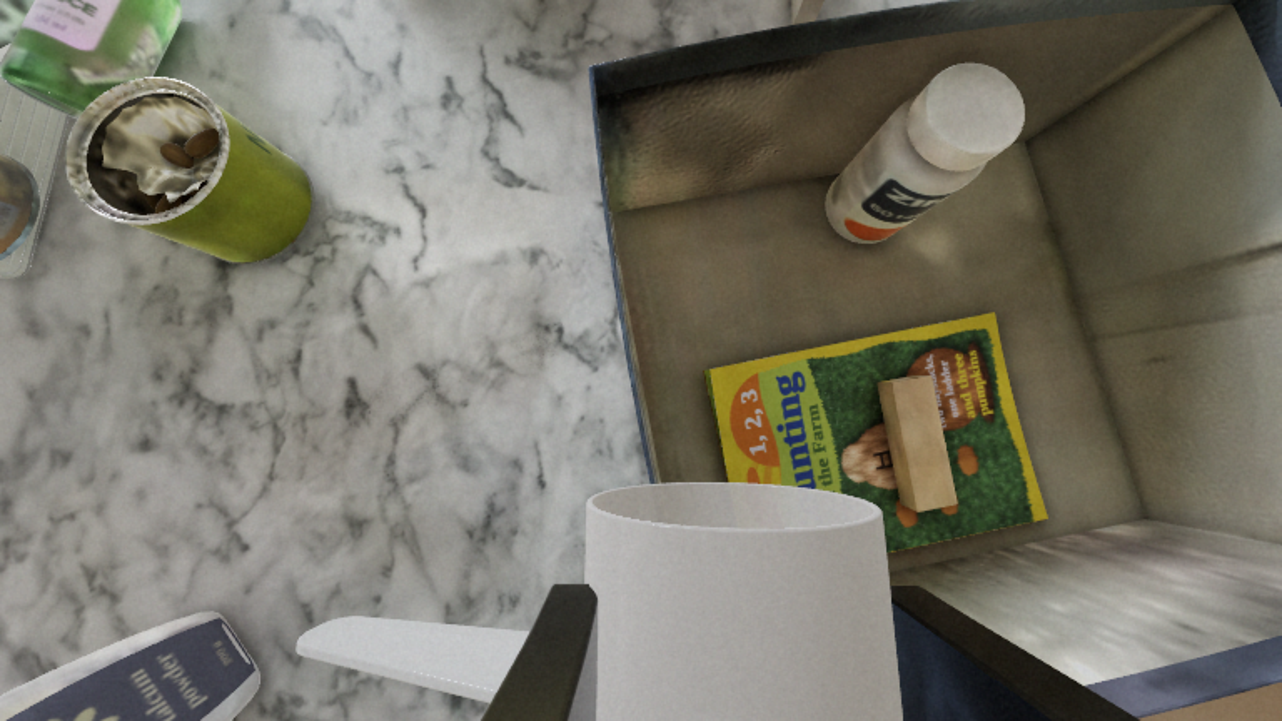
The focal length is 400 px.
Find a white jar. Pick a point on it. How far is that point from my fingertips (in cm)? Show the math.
Where the fingertips would meet: pixel (733, 651), depth: about 6.0 cm
White jar: pixel (858, 207), depth: about 24.4 cm
Ahead = object depth - fingertip depth = 24.4 - 6.0 = 18.4 cm
Right of the fingertips: about 11.8 cm
Down from the fingertips: about -13.6 cm
Distance = sqrt(ahead^2 + right^2 + down^2) = sqrt(18.4^2 + 11.8^2 + (-13.6)^2) = 25.7 cm
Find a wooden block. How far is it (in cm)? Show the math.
Position in the image: (922, 484)
Opposite edges: (903, 377), (930, 508)
Size in pixels = sqrt((930 - 903)^2 + (508 - 377)^2) = 134 px
Real size: about 7.7 cm
Distance from the camera = focal length * real size / size in pixels = 400 * 7.7 / 134 = 23.0 cm
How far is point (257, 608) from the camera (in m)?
0.25
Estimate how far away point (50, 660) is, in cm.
24.2
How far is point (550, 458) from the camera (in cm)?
25.9
